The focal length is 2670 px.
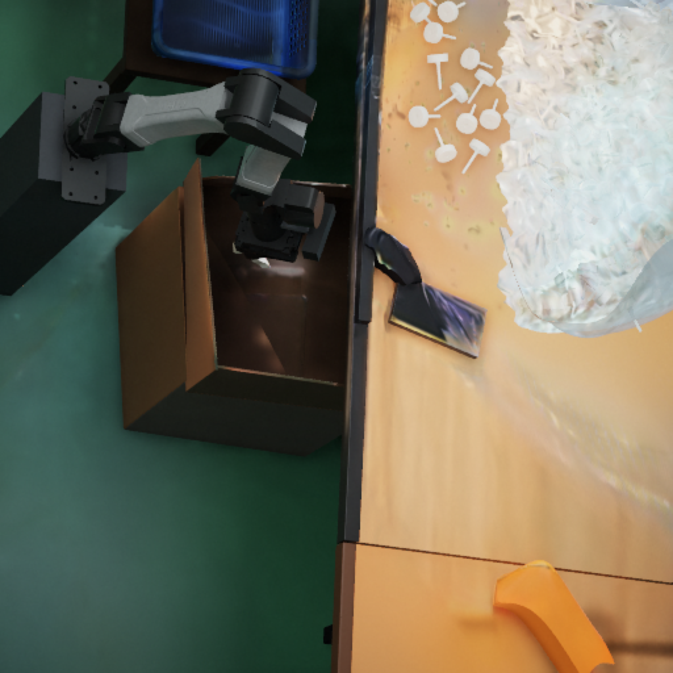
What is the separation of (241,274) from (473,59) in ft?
1.701

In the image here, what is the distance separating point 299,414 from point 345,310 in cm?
19.3

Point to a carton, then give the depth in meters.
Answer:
(142, 324), 4.556 meters

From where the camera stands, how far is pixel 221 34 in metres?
4.444

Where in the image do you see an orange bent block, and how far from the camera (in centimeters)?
(546, 588), 412.1 centimeters

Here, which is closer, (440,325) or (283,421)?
(440,325)

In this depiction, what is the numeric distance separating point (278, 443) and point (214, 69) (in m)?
0.685

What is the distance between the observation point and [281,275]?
442.5cm

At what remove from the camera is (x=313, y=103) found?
3.856 m

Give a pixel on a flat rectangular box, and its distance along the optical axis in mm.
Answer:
(459,329), 4237 mm

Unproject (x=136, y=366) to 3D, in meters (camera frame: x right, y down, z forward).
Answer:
(-0.344, 0.051, 4.585)

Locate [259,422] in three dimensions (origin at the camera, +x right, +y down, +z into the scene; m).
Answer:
(-0.131, 0.147, 4.545)

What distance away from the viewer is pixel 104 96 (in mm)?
4009

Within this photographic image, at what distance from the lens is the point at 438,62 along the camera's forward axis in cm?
434.0

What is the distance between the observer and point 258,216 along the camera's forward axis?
13.485ft

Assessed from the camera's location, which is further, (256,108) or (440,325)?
(440,325)

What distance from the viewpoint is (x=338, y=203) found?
4.490 metres

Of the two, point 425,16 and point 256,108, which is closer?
point 256,108

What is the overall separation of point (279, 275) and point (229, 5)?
461 millimetres

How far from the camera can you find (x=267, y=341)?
4.390 m
